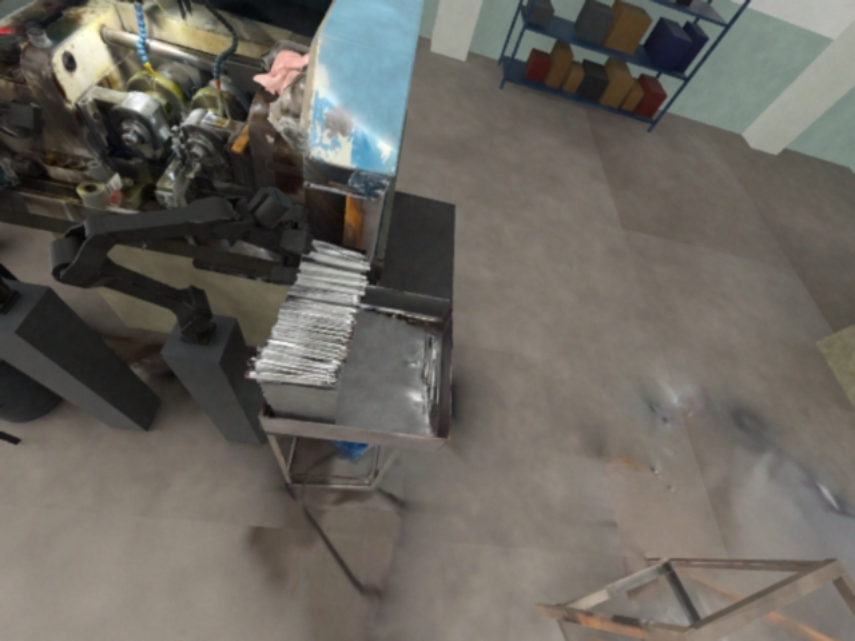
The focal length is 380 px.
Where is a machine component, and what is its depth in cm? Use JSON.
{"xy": [205, 131], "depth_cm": 105.2}
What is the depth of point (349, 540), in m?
1.56
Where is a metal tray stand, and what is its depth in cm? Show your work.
Position in the image: (392, 402)
Edges: (351, 441), (370, 285)
Apparent span = sqrt((370 - 351)^2 + (441 - 285)^2) = 157 px
Actual span ≈ 46.1 cm
Distance = focal length * actual span / apparent span = 380 * 46.1 / 157 = 111.6 cm
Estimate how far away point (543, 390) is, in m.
2.16
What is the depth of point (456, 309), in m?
2.33
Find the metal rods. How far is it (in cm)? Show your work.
Position in the image: (306, 379)
Edges: (244, 373), (336, 384)
Apparent span = sqrt((336 - 244)^2 + (384 - 373)^2) = 93 px
Actual span ≈ 17.1 cm
Distance = focal length * actual span / apparent span = 380 * 17.1 / 93 = 69.9 cm
